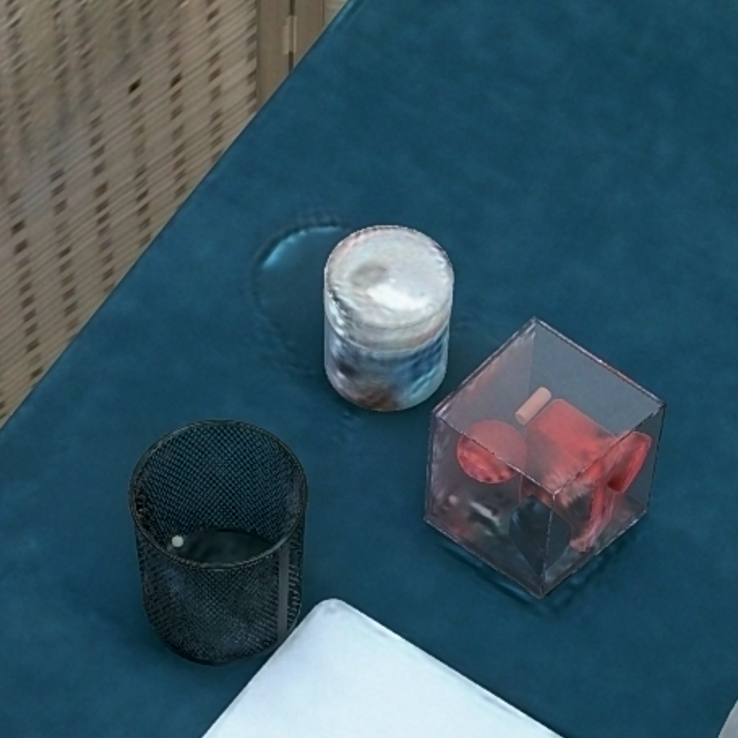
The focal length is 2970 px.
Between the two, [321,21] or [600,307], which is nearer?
[600,307]

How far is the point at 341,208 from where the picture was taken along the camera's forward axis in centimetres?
172.3

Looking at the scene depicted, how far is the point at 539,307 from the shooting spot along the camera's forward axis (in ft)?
5.52

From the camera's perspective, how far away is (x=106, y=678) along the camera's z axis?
153.5 centimetres

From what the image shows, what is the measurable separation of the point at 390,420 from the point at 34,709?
26.0cm

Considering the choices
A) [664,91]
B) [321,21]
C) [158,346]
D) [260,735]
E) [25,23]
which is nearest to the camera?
[260,735]

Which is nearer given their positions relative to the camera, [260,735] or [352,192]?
[260,735]

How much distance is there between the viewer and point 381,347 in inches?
62.51

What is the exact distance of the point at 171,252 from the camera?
1.70 metres

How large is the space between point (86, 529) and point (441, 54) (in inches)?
15.61

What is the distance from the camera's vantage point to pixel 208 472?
1.61 metres

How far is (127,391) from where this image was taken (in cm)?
164.3

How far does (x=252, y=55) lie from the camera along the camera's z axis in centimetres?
239.4

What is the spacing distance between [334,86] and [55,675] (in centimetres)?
43.2

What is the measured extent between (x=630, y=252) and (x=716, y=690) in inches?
11.44

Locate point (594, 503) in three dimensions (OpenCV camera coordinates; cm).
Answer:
(11.7, 7.0, 153.3)

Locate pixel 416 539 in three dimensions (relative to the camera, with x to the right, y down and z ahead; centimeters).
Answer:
(2.5, 9.1, 158.9)
